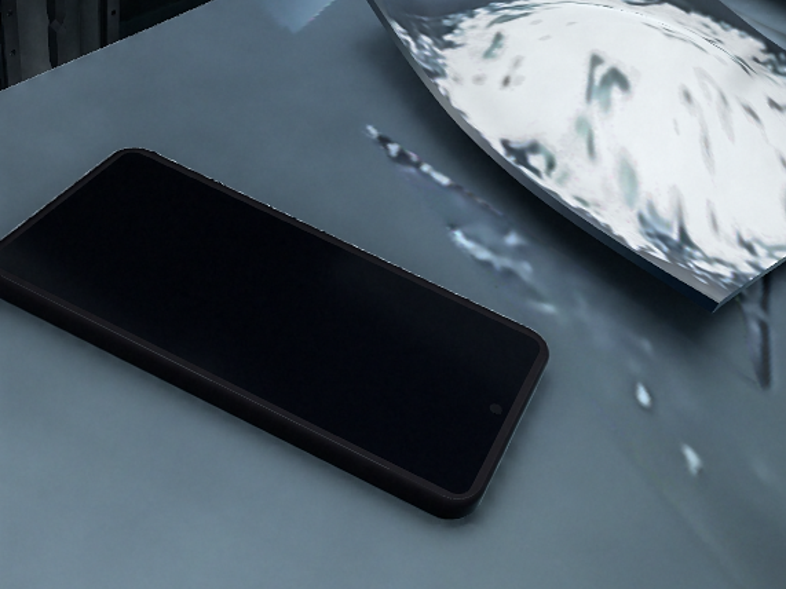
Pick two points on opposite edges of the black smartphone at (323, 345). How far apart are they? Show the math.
Actual size ≈ 15.9 cm
Opposite edges: (42, 207), (511, 437)
Size in the image = √((511 − 42)² + (437 − 207)²) = 522 px
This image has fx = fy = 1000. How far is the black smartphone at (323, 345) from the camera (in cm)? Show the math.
Distance from the camera = focal length × actual size / size in the image = 1000 × 15.9 / 522 = 30.5 cm
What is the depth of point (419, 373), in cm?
29.5
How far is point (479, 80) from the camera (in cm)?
39.6
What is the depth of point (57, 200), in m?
0.31
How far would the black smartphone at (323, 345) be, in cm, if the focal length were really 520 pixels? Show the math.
Distance from the camera = focal length × actual size / size in the image = 520 × 15.9 / 522 = 15.8 cm
